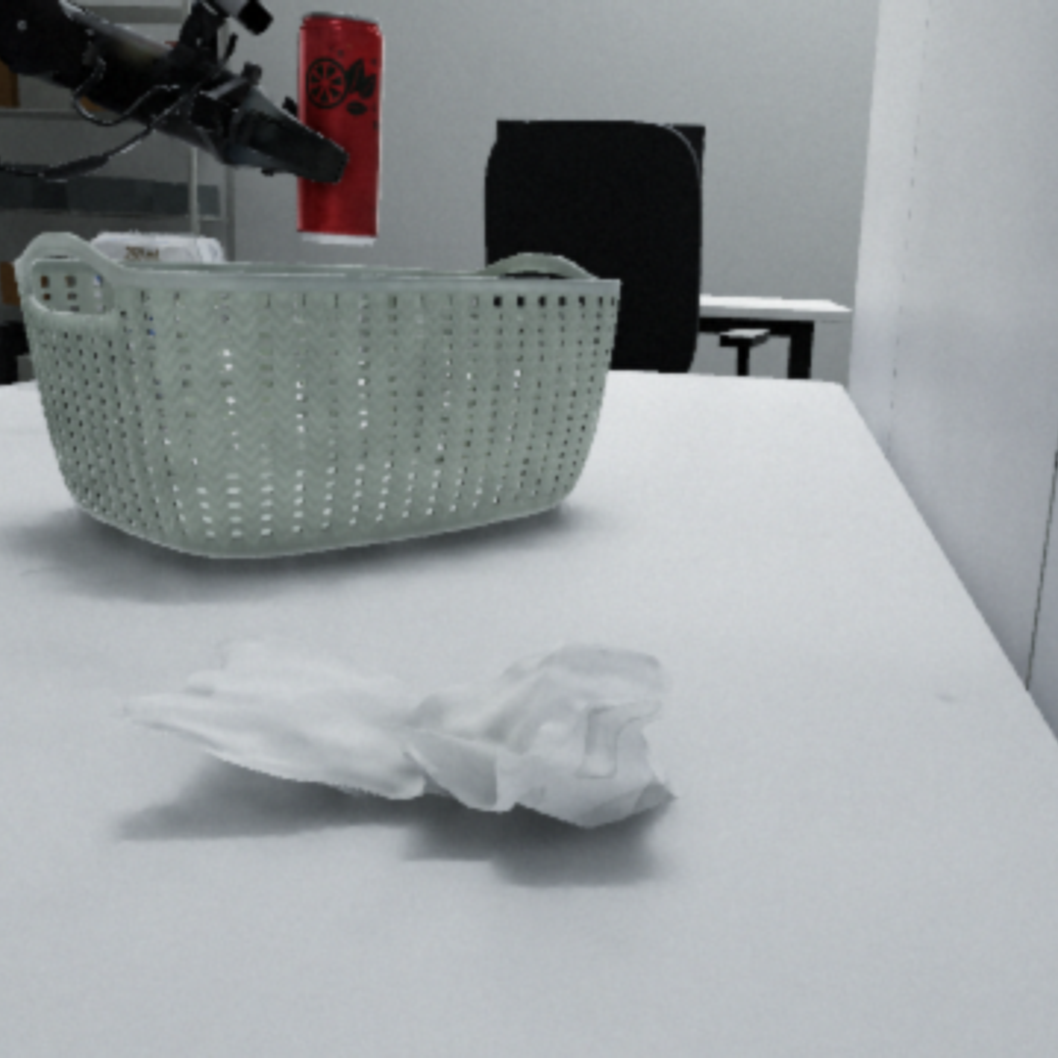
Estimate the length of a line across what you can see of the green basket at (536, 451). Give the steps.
Real span ≈ 21.7 cm
Edge pixels: (38, 390), (599, 415)
Span in pixels = √((599 − 38)² + (415 − 390)²) = 562 px
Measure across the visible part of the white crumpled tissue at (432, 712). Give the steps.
Real span ≈ 9.2 cm
Edge pixels: (188, 678), (646, 742)
Span in pixels = √((646 − 188)² + (742 − 678)²) = 462 px
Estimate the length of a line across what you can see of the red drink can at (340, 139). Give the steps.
Real span ≈ 14.8 cm
Edge pixels: (340, 11), (340, 243)
Span in pixels = 243 − 11 = 232 px
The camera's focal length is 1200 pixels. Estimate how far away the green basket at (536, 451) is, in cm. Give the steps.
Distance from the camera = focal length × real span / span in pixels = 1200 × 21.7 / 562 = 46.3 cm
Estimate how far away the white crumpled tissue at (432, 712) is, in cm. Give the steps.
Distance from the camera = focal length × real span / span in pixels = 1200 × 9.2 / 462 = 23.9 cm
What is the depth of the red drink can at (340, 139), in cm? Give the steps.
Distance from the camera = focal length × real span / span in pixels = 1200 × 14.8 / 232 = 76.6 cm
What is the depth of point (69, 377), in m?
0.407
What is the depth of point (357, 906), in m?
0.198
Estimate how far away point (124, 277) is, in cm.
36.4
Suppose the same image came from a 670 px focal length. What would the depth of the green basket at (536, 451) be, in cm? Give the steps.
Distance from the camera = focal length × real span / span in pixels = 670 × 21.7 / 562 = 25.9 cm
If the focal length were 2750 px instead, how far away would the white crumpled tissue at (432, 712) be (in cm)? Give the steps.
Distance from the camera = focal length × real span / span in pixels = 2750 × 9.2 / 462 = 54.8 cm
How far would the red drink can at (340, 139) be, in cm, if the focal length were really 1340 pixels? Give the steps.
Distance from the camera = focal length × real span / span in pixels = 1340 × 14.8 / 232 = 85.5 cm
